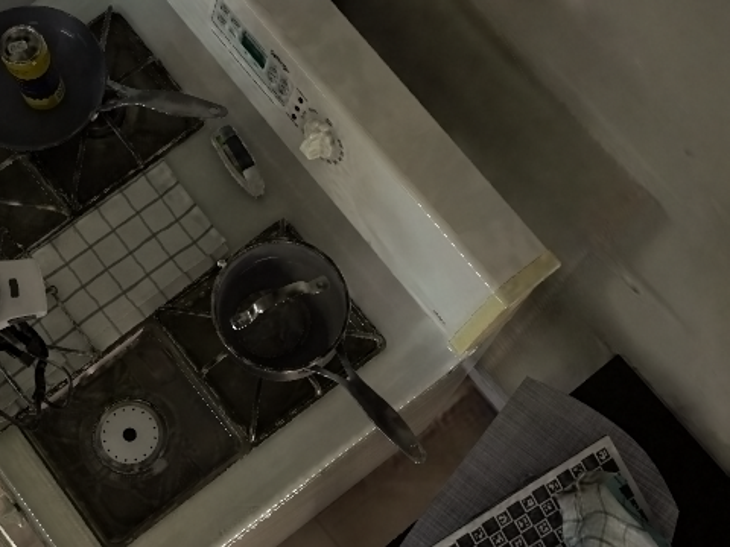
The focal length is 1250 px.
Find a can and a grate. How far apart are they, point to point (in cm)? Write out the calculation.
Can: pixel (31, 75), depth ≈ 155.1 cm
Grate: pixel (96, 353), depth ≈ 159.2 cm
Gap across the image ≈ 35.7 cm
Depth gap = 159.2 − 155.1 = 4.1 cm
Straight-line distance = √(gap across the image² + depth gap²) = √(35.7² + 4.1²) = 35.9 cm
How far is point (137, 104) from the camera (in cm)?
159.7
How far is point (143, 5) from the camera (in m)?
1.744
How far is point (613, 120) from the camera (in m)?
1.346
